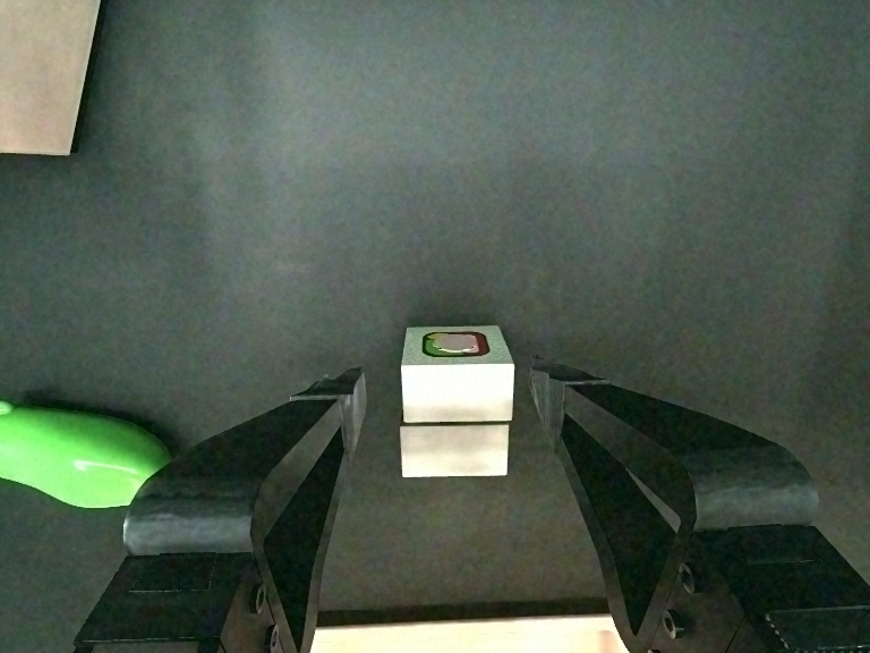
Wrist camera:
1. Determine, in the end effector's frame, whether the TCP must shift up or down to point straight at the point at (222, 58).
up
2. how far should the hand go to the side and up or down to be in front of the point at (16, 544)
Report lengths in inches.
left: 8.0 inches, then down: 4.4 inches
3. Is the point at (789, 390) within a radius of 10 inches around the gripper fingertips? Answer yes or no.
yes
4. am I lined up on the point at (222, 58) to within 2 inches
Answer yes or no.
no
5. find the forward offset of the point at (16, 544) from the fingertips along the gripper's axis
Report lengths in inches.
0.8 inches
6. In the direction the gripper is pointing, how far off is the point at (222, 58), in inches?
2.0 inches
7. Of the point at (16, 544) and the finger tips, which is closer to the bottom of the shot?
the point at (16, 544)
